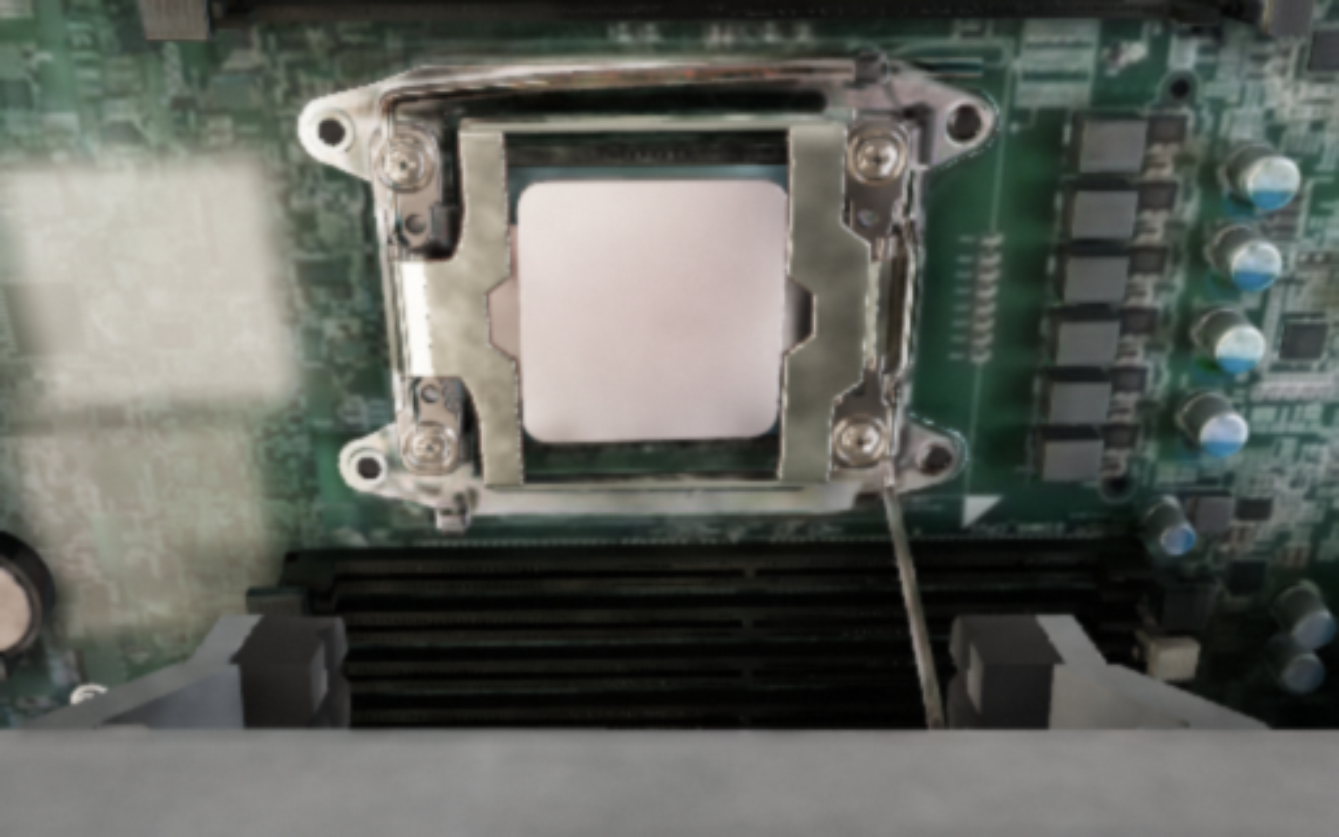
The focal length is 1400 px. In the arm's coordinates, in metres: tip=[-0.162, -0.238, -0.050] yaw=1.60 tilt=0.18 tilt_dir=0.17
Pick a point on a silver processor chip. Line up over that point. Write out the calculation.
Silver processor chip: at (678, 294)
Spot straight below the gripper: (645, 481)
Error right in the image: about 0.006 m
Error up in the image: about 0.032 m
Image right, in the arm's axes = (cos(yaw), sin(yaw)) = (cos(1.60), sin(1.60)) = (-0.029, 1.000)
Image up, in the arm's axes = (-sin(yaw), cos(yaw)) = (-1.000, -0.029)
Move = error right * image right + error up * image up = 0.006 * (-0.029, 1.000) + 0.032 * (-1.000, -0.029) = (-0.032, 0.005) m
Goal = tip + move = (-0.162, -0.238) + (-0.032, 0.005) = (-0.194, -0.233) m
Length of the move = sqrt((-0.032)^2 + 0.005^2) = 0.032 m
Already lined up (within 0.02 m)? 0.032 >= 0.02, so no
